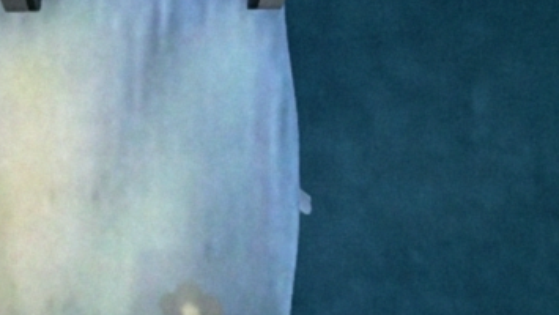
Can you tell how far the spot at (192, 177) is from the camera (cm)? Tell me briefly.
It's roughly 12.7 centimetres from the lens.
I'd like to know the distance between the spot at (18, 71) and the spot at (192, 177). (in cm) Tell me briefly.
Around 4.6 centimetres.
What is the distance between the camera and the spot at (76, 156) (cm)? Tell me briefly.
12.6 centimetres, roughly.
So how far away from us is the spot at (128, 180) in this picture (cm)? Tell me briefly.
It's roughly 12.6 centimetres from the lens.
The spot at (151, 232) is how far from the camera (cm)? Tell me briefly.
12.6 centimetres or so.
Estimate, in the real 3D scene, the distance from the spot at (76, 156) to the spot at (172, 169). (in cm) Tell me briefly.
2.1 centimetres
